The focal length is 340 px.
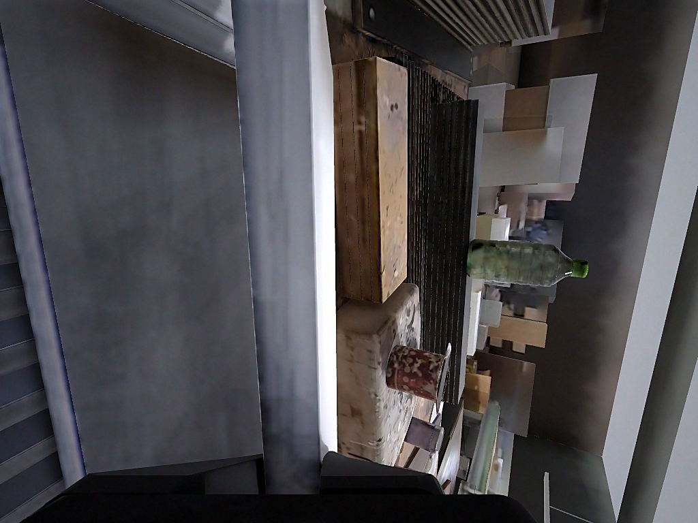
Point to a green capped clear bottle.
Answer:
(499, 258)

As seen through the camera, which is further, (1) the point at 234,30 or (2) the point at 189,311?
(2) the point at 189,311

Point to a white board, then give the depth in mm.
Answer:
(265, 29), 61 mm

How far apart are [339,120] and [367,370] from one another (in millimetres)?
343

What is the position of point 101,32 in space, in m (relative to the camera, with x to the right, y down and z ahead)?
(-0.075, -0.069, 0.102)

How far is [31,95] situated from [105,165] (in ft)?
0.08

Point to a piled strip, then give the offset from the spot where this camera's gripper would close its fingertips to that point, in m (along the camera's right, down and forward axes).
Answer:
(542, 7), offset (0.404, -0.583, 0.558)

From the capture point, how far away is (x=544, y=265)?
594 millimetres

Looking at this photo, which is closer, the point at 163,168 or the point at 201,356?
the point at 163,168

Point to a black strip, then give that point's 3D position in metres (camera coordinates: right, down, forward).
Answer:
(469,229), at (0.237, -0.062, 0.659)

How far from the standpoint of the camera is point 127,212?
0.11 metres

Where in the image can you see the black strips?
(450,172)

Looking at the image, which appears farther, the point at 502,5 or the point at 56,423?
the point at 502,5

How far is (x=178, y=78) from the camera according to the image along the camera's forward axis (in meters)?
0.13

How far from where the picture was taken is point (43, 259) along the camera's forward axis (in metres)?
0.09

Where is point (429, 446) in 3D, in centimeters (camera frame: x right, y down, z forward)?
(19.2, 44.4, 80.9)

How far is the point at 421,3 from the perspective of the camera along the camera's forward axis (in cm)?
62.0

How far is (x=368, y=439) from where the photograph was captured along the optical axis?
20.09 inches

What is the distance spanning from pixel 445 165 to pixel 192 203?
0.58 metres

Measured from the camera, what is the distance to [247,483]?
0.253ft

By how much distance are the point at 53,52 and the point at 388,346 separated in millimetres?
455

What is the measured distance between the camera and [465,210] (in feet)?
2.13
